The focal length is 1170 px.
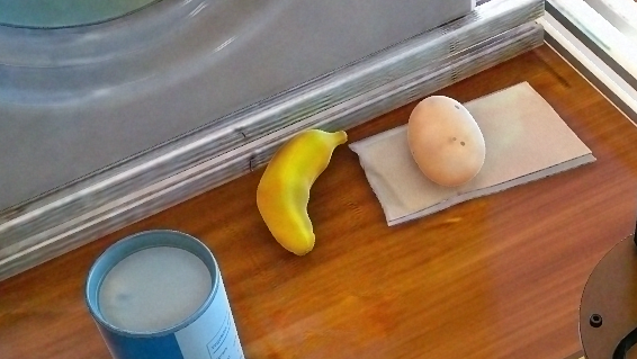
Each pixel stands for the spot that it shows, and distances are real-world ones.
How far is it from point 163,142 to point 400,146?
13.6 centimetres

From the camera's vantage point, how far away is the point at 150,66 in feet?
2.07

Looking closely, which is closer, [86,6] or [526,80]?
[86,6]

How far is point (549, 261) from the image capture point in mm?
613

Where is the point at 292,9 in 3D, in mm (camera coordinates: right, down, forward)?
(-14, -92, 634)

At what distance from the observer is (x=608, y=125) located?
2.215 feet

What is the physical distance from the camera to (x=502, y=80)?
2.340 feet

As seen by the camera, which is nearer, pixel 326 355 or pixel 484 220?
pixel 326 355

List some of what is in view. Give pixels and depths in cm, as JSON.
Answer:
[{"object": "yellow banana", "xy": [280, 217], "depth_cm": 63.0}, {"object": "light brown potato", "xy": [437, 143], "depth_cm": 63.6}, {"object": "blue soup can", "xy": [167, 337], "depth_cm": 51.1}]

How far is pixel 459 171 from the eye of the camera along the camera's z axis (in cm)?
63.1

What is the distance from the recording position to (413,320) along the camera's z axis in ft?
1.96

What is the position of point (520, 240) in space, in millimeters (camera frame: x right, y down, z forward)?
(108, 32, 626)

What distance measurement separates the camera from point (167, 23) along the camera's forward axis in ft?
2.09

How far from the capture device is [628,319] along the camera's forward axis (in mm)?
411

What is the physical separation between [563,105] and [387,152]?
10.9cm

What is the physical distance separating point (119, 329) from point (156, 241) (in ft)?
0.18

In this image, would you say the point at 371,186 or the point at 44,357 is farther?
the point at 371,186

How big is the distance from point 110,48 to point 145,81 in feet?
0.09
